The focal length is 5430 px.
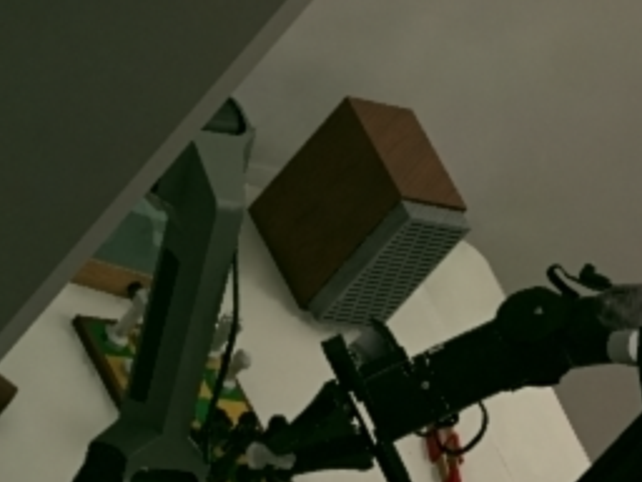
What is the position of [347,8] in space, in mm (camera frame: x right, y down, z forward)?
(23, -205, 4805)

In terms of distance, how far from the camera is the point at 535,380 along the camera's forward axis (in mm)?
4421

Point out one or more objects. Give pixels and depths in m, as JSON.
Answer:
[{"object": "speaker grille", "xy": [394, 262], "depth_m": 4.765}]

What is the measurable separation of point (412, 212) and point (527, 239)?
0.46m

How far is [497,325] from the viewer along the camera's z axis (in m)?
4.40

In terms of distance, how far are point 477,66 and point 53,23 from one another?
1314mm

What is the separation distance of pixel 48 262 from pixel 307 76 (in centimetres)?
126.2

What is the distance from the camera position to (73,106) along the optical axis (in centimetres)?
363.0

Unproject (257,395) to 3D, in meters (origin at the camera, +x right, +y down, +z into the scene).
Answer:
(-0.055, 0.132, 4.654)

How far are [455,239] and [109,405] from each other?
0.43m

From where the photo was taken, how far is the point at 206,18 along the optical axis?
11.627 feet

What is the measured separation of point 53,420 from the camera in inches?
174.42

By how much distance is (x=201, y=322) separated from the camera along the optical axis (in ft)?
13.25

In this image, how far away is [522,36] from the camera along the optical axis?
4.93m

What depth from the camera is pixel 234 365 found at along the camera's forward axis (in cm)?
458.9
